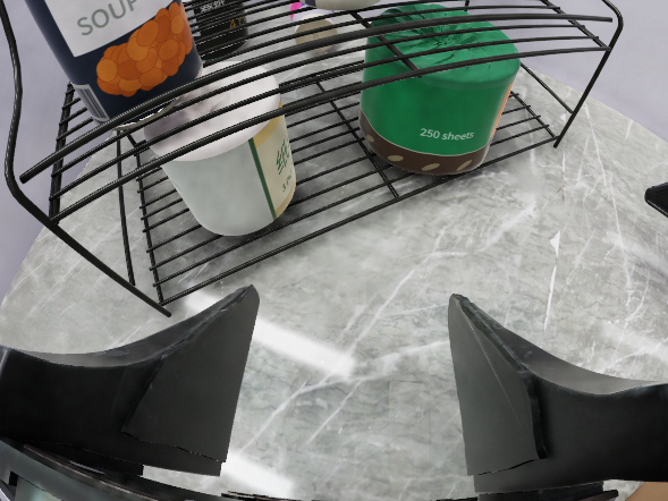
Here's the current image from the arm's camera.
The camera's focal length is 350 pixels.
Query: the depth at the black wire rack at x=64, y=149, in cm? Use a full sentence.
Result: Seen from the camera, the black wire rack at x=64, y=149 lies at a depth of 12.5 cm.
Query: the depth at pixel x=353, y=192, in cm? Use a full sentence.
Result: Seen from the camera, pixel x=353, y=192 lies at a depth of 30.6 cm.
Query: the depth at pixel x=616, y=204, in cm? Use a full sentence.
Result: Seen from the camera, pixel x=616, y=204 lies at a depth of 29.7 cm.
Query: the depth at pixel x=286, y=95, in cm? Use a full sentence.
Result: Seen from the camera, pixel x=286, y=95 lies at a depth of 36.8 cm.
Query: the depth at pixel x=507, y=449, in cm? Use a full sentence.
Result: Seen from the camera, pixel x=507, y=449 lies at a depth of 7.3 cm.
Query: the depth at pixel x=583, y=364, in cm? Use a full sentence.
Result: Seen from the camera, pixel x=583, y=364 lies at a depth of 22.9 cm.
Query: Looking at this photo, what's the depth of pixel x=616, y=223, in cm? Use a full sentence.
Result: In this image, the depth of pixel x=616, y=223 is roughly 28.6 cm.
